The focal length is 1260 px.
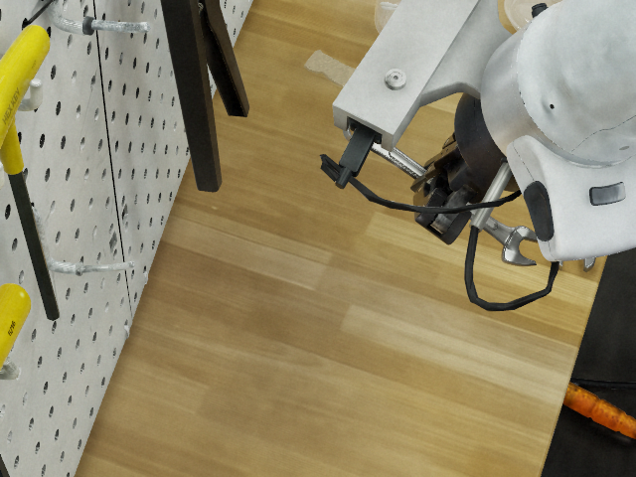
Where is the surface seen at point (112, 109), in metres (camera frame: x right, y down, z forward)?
(-0.125, -0.079, 0.770)

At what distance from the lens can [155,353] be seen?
895mm

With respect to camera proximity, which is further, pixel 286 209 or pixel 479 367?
pixel 286 209

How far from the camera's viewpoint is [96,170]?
2.492ft

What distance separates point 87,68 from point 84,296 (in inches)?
6.04

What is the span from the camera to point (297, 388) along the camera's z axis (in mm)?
883

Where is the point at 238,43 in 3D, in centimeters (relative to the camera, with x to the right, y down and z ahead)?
(-7.0, -17.4, 112.0)

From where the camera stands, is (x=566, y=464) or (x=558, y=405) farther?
(x=566, y=464)

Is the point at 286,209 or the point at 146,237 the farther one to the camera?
the point at 286,209

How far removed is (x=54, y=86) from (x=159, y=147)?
261 millimetres

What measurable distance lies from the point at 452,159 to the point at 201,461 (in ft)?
0.863

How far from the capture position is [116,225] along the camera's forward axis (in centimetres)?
82.5

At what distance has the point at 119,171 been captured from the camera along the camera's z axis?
81.5 centimetres

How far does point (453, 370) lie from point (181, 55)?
12.51 inches

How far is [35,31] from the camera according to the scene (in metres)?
0.562

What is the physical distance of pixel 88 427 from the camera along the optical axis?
2.757 feet

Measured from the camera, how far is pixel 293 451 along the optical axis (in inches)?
33.43
